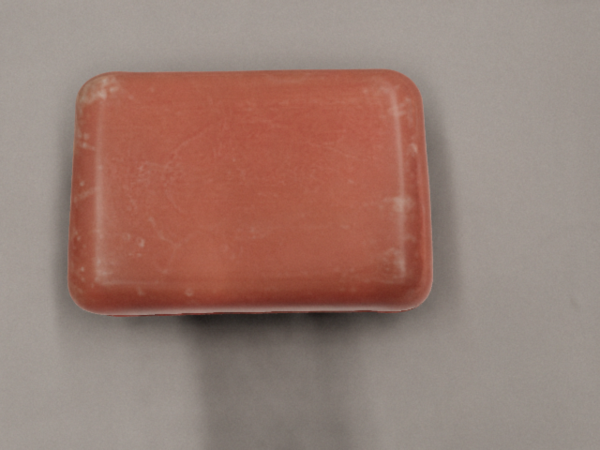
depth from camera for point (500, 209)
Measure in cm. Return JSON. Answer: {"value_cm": 16.9}
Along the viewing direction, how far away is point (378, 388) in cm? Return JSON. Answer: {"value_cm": 16.0}
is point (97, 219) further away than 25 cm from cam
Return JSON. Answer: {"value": false}
